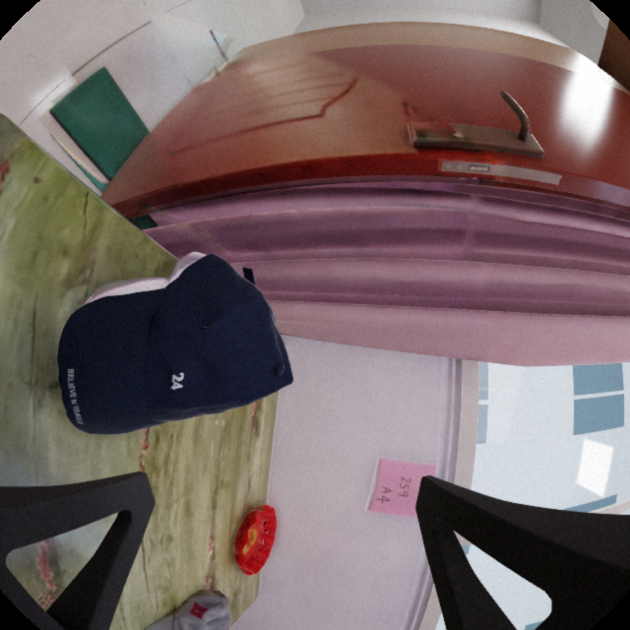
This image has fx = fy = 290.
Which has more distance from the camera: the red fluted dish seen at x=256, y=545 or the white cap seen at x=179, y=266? red fluted dish
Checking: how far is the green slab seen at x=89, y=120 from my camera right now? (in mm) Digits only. 506
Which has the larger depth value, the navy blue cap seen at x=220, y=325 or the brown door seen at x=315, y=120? brown door
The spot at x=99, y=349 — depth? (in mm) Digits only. 190
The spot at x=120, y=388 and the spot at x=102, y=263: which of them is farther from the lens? spot at x=102, y=263
